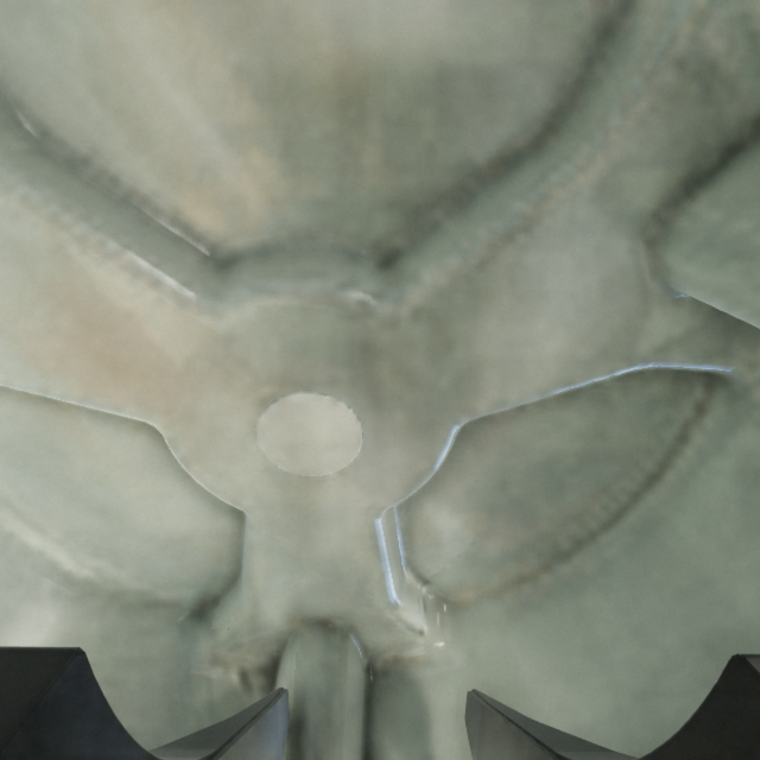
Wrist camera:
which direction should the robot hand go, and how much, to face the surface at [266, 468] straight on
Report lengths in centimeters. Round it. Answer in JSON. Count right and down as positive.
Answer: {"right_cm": -3, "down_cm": -7}
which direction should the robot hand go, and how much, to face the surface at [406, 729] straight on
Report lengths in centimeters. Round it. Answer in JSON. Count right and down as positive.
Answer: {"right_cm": 1, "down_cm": 3}
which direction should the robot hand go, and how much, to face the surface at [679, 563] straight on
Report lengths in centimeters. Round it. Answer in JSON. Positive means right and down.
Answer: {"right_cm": 9, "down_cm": -4}
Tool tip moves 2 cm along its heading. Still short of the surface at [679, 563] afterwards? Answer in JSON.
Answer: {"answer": false}
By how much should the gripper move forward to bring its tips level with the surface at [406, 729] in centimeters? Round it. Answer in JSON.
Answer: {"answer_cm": 1}
